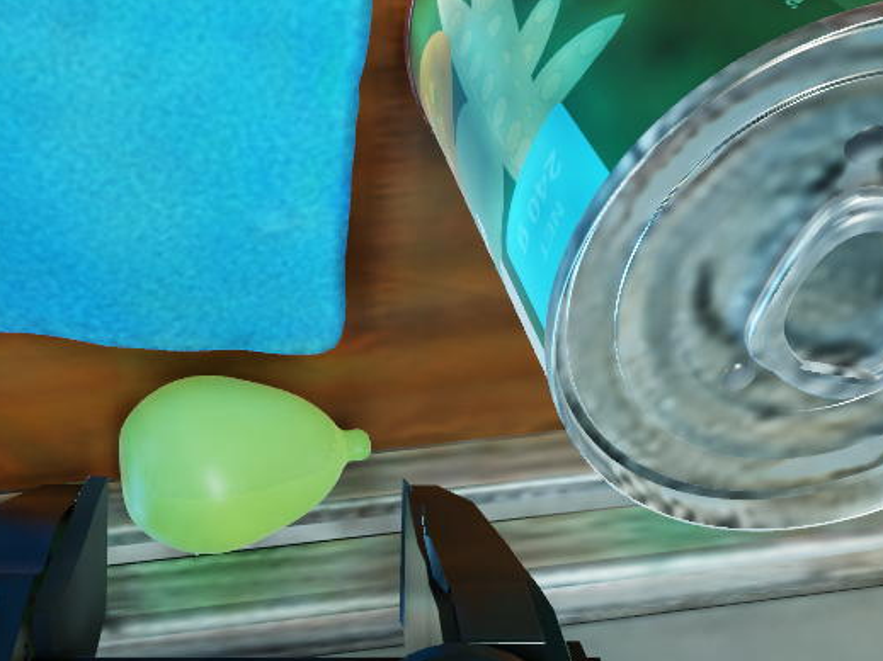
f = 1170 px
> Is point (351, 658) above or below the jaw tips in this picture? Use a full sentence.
Point (351, 658) appears below the jaw tips in the picture.
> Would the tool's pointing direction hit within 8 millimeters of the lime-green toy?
No
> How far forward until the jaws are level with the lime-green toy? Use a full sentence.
Along the tool axis, the lime-green toy sits beyond the tool tip by 7 millimeters.
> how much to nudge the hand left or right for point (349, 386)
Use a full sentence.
For the fingers to line up with point (349, 386), the hand should shift 17 millimeters right.
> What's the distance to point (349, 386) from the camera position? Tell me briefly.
From the lens, point (349, 386) is about 225 millimeters away.
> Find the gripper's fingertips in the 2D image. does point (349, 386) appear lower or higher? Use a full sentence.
Point (349, 386) is higher in the 2D image.
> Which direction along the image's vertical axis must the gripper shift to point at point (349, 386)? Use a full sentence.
To aim directly at point (349, 386), the end effector must shift, in its own camera frame, up.
